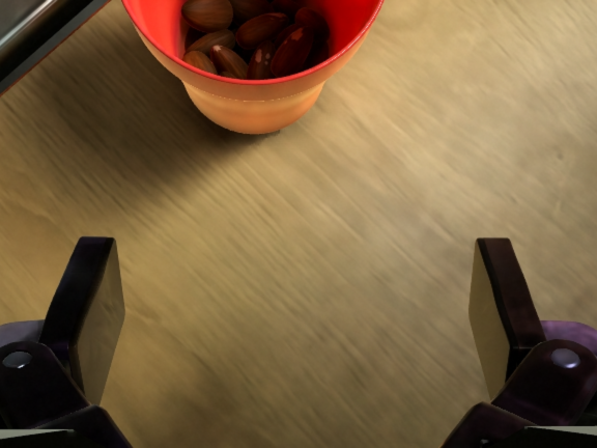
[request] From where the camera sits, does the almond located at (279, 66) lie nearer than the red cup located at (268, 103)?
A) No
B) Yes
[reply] A)
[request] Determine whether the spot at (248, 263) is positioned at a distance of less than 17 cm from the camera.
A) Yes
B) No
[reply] B)
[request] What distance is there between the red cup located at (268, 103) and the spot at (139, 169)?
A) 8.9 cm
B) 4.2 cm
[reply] A)
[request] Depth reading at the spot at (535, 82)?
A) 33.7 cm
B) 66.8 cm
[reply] A)
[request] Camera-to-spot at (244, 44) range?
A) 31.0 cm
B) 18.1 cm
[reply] A)
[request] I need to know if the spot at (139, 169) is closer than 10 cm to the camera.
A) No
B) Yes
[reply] A)
